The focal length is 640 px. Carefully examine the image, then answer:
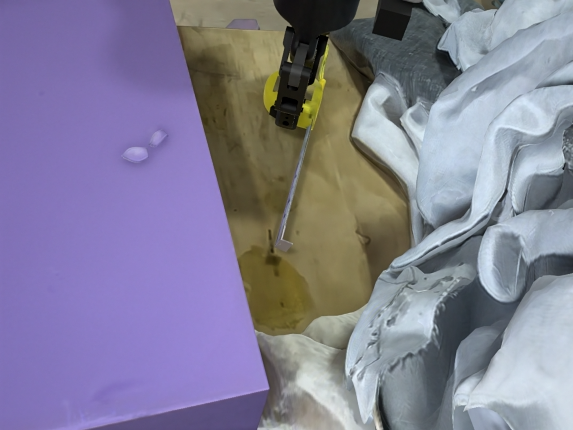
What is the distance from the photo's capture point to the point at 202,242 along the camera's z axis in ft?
1.296

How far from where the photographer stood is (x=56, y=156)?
0.416m

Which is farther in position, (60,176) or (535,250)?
(60,176)

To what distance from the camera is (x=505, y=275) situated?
1.193ft

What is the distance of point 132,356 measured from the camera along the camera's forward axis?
34.7 cm

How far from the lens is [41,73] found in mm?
455

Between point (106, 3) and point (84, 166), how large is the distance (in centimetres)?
16.7

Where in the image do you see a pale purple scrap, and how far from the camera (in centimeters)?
[132,155], 42.0 centimeters

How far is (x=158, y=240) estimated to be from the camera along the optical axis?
1.283ft

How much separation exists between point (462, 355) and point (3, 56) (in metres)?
0.372

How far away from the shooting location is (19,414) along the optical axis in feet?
1.054

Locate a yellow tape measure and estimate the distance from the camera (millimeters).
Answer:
[311,95], 644 millimeters

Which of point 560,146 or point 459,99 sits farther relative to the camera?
point 459,99

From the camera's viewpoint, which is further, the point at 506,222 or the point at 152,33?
the point at 152,33

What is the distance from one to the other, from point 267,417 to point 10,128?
0.860 ft

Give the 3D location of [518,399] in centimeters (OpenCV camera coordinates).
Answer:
(9.0, 7.1, 24.8)

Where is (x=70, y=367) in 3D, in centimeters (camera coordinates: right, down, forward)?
(-11.5, 8.1, 33.9)

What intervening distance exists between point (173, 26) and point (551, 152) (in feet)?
0.974

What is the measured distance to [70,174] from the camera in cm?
40.9
